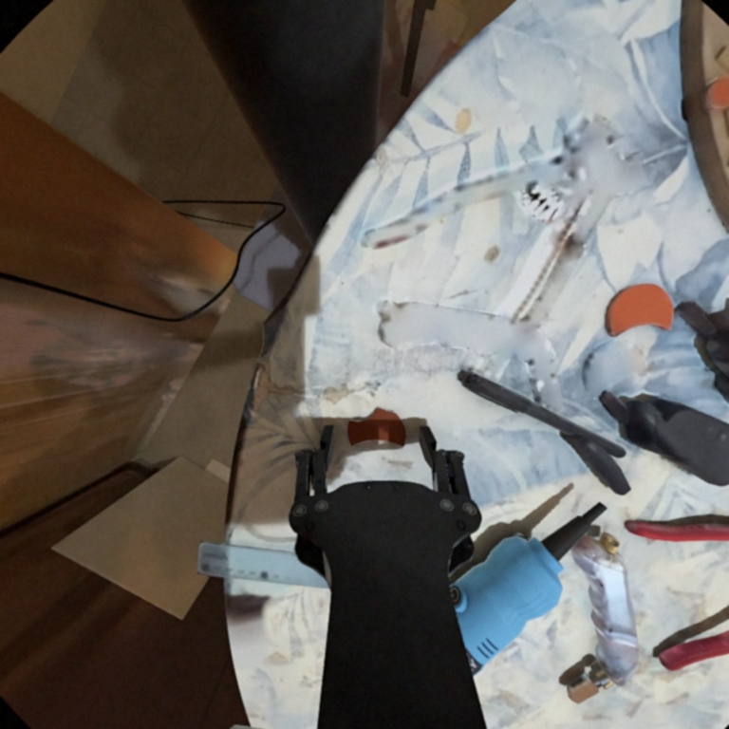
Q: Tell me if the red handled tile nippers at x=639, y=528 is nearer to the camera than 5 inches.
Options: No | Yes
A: No
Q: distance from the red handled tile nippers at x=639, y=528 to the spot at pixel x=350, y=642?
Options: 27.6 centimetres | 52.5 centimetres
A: 27.6 centimetres
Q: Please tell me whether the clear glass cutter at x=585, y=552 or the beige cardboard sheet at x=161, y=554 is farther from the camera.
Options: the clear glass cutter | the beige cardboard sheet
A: the beige cardboard sheet
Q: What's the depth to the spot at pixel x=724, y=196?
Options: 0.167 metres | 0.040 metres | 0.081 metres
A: 0.167 metres
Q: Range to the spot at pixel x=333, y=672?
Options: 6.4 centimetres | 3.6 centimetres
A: 6.4 centimetres
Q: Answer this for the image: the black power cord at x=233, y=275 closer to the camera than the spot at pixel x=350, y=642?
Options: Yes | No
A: No
